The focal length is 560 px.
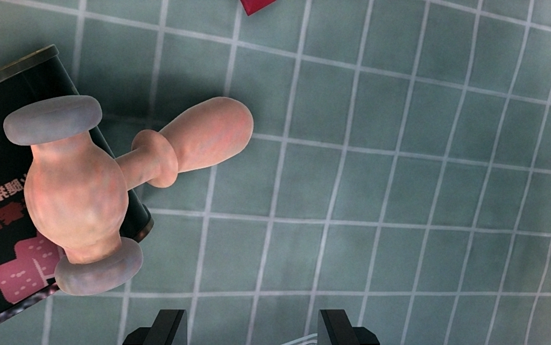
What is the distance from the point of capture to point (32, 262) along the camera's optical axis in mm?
239

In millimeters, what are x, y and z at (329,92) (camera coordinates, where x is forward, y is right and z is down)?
(330, 32, -47)

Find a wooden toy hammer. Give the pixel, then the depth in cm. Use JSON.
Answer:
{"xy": [79, 180], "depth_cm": 20.4}

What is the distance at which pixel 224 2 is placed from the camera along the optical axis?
0.967 ft

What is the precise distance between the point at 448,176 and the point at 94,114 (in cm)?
25.0

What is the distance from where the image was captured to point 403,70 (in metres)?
0.345

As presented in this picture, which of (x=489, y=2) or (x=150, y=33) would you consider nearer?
(x=150, y=33)

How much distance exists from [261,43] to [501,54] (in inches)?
6.54

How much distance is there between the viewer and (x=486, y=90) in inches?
14.51

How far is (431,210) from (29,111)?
26.8 cm

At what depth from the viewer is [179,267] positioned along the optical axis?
31.8 centimetres

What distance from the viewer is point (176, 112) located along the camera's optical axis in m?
0.299

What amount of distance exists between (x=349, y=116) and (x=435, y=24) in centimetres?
8.0

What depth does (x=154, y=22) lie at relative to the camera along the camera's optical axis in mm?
285

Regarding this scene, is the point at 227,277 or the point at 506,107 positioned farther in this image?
the point at 506,107

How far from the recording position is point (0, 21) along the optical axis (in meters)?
0.260

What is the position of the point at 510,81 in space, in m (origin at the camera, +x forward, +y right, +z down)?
(0.375, 0.158, -0.061)

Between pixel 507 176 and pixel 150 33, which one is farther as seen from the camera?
pixel 507 176
